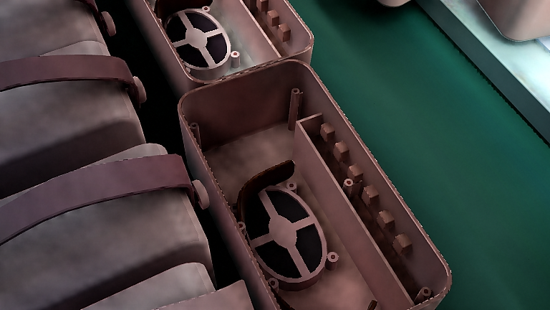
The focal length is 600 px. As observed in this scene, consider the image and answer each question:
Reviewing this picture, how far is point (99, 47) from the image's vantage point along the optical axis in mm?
343

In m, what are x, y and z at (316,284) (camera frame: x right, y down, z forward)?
(0.024, 0.075, 0.347)

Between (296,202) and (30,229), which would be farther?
(296,202)

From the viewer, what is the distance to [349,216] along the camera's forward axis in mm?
337

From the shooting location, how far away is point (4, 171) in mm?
303

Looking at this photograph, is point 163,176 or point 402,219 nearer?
point 163,176

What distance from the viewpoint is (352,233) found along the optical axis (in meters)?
0.342

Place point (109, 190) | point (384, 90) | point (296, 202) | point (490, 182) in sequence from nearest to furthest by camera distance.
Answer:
point (109, 190) → point (296, 202) → point (490, 182) → point (384, 90)

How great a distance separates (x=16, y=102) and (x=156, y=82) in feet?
0.439

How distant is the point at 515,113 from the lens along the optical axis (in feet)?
1.432

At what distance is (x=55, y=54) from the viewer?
33.5cm

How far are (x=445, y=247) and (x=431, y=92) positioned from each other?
12.7 cm

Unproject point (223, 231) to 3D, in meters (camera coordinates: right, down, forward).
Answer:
(-0.030, 0.044, 0.346)

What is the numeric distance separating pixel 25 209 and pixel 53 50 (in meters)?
0.125

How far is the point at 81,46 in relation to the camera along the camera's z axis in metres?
0.338

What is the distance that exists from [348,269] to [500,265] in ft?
0.310

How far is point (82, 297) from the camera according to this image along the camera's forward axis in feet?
0.868

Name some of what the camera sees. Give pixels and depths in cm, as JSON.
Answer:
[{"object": "curved strap", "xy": [267, 178], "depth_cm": 36.4}]
